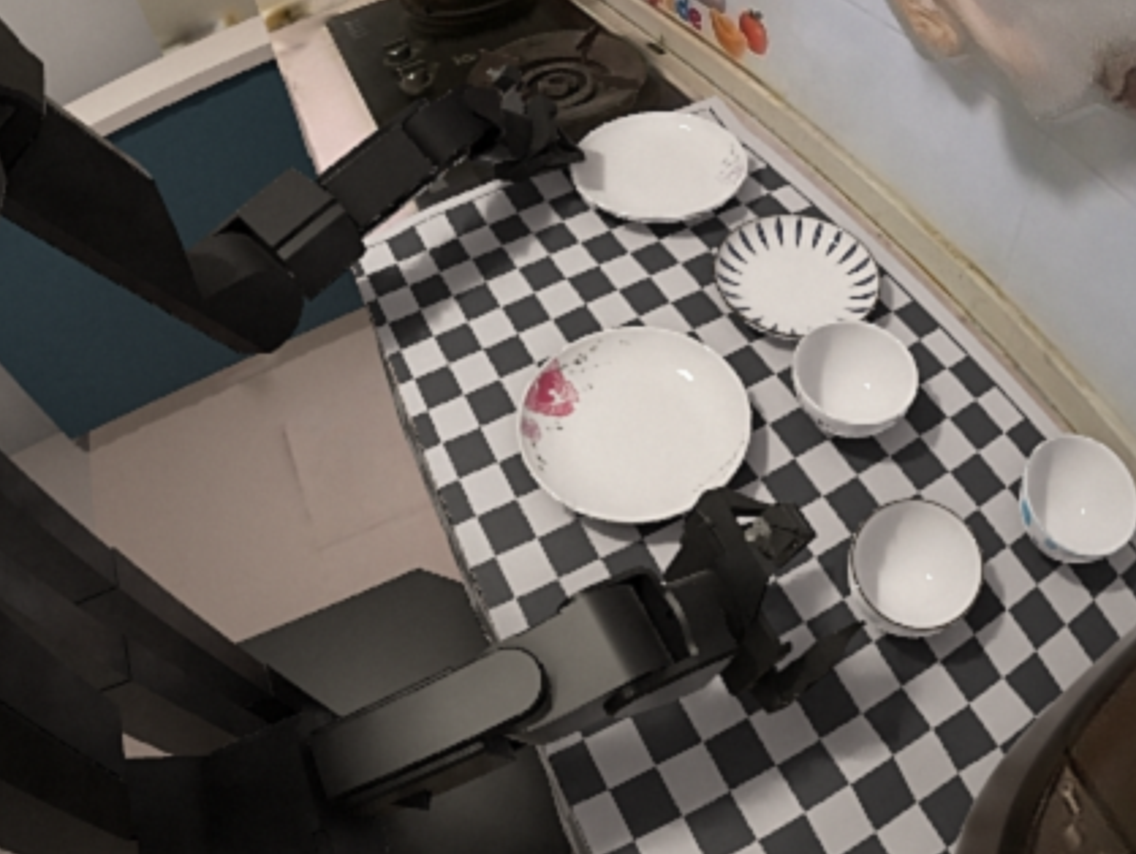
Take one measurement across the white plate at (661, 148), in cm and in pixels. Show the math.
Physical size ≈ 21.5 cm
Edge pixels: (570, 167), (747, 167)
Apparent size = 747 − 570 = 177 px
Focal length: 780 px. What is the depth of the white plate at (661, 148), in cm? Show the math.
Distance from the camera = focal length × physical size ÷ apparent size = 780 × 21.5 ÷ 177 = 94.7 cm
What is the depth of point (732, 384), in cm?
68.4
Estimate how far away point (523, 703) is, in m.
0.396
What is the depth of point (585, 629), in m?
0.419
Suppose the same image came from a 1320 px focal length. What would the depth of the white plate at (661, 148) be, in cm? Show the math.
Distance from the camera = focal length × physical size ÷ apparent size = 1320 × 21.5 ÷ 177 = 160.3 cm
